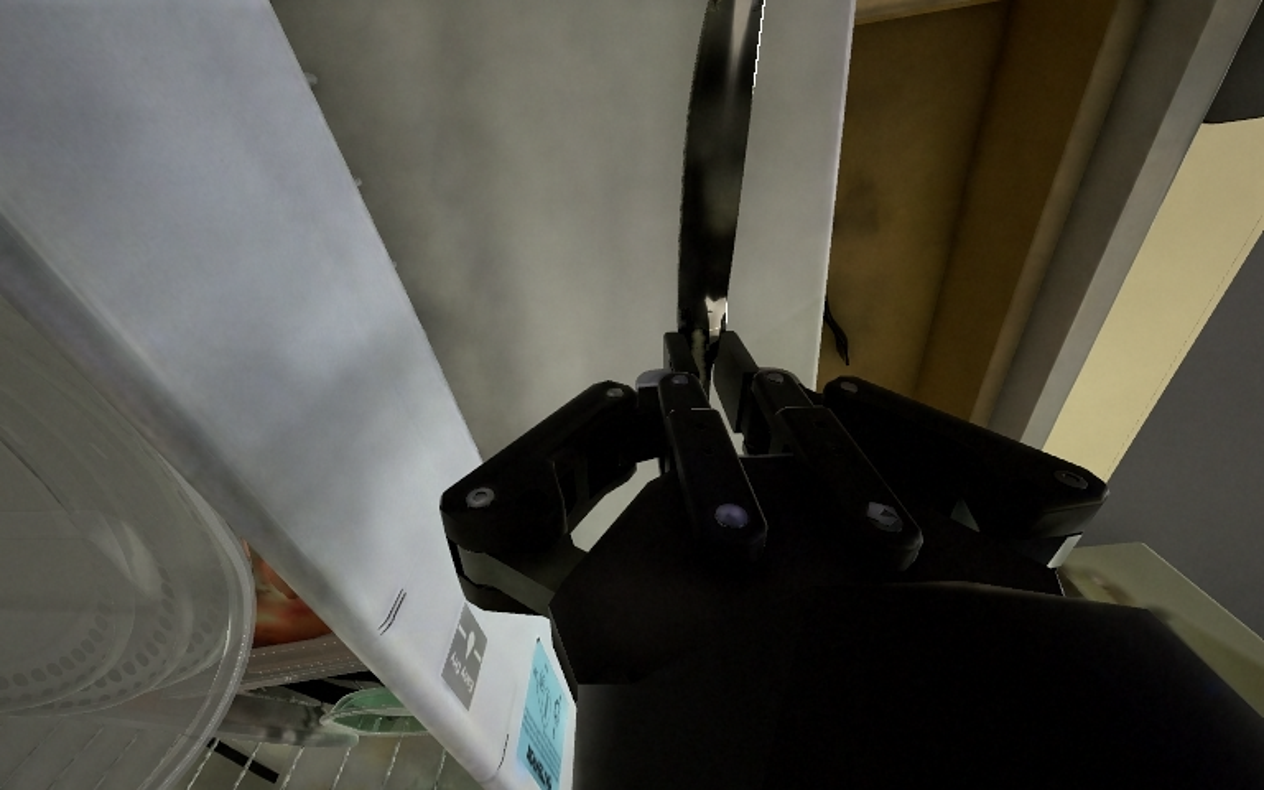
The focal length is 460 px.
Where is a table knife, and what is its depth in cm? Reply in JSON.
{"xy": [711, 144], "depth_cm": 13.3}
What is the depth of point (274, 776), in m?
0.547
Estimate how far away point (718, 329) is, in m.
0.163
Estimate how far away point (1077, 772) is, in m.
0.030
